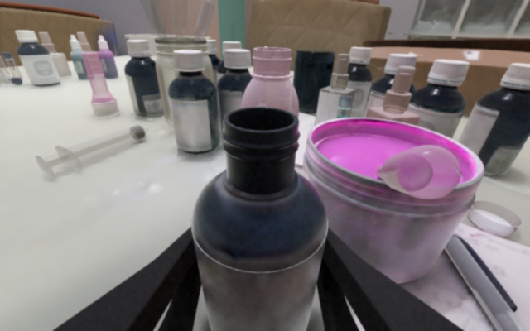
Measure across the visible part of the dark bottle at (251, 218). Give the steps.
Real span: about 4.4 cm
Opposite edges: (192, 218), (327, 218)
Span in the image = 327 - 192 = 135 px
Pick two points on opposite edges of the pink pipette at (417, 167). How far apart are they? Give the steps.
Real span: about 1.3 cm
Opposite edges: (410, 149), (430, 198)
Span in the image = sqrt((430 - 410)^2 + (198 - 149)^2) = 53 px
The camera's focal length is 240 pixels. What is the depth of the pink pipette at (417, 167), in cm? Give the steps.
Depth = focal length * real span / span in the image = 240 * 1.3 / 53 = 5.9 cm
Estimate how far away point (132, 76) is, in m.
0.325
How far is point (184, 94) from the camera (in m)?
0.226
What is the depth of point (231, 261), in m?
0.068
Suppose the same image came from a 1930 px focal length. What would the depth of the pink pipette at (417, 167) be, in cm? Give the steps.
Depth = focal length * real span / span in the image = 1930 * 1.3 / 53 = 47.3 cm
